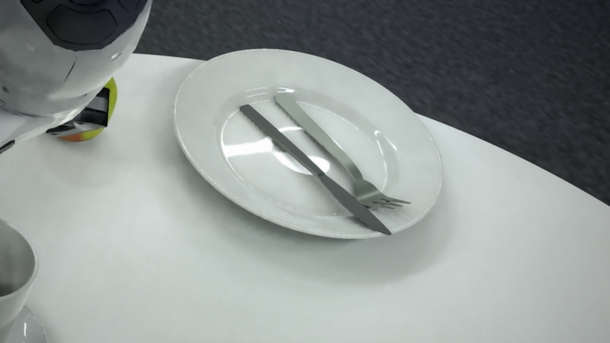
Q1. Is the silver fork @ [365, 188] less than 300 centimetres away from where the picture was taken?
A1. Yes.

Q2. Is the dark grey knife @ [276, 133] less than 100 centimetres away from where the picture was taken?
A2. No.

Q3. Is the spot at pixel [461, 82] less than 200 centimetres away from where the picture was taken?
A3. No.

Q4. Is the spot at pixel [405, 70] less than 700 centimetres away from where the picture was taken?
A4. Yes.

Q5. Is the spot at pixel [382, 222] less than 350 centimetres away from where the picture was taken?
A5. Yes.

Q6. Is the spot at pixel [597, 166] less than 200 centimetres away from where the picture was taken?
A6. No.

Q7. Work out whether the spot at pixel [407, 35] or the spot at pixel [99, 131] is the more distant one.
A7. The spot at pixel [407, 35].

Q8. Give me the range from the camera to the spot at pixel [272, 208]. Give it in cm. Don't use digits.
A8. One hundred forty-four centimetres.

